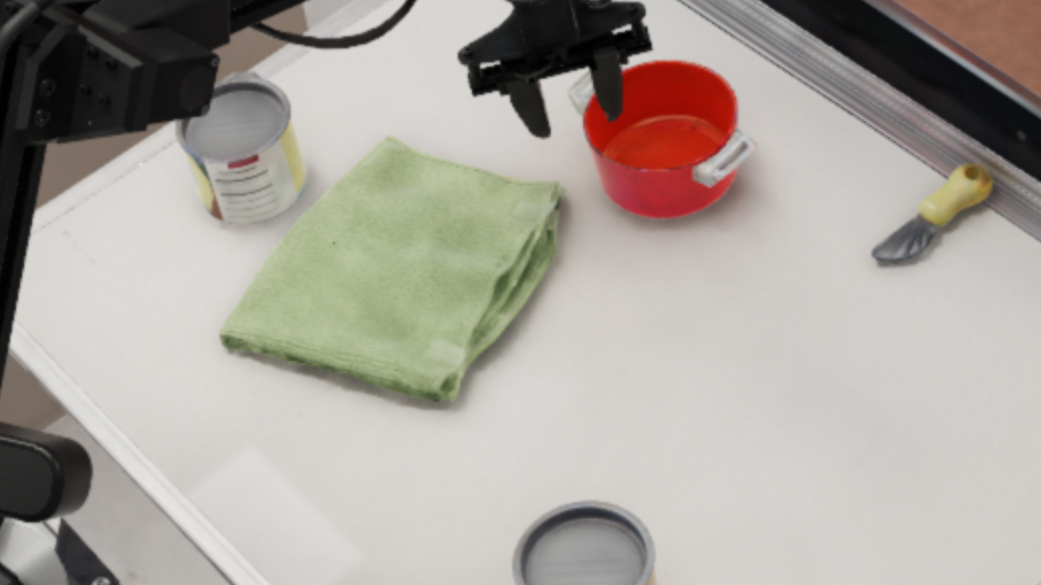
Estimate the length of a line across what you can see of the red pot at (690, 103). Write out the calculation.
Real size ≈ 9.5 cm
Edges: (641, 62), (695, 211)
Size in pixels = √((695 - 641)² + (211 - 62)²) = 158 px
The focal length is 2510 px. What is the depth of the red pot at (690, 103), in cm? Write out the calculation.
Depth = focal length · real size / size in pixels = 2510 · 9.5 / 158 = 150.9 cm
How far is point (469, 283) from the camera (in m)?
1.370
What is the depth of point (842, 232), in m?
1.386
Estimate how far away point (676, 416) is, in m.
1.313
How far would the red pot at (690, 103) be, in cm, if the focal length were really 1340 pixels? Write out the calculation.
Depth = focal length · real size / size in pixels = 1340 · 9.5 / 158 = 80.6 cm
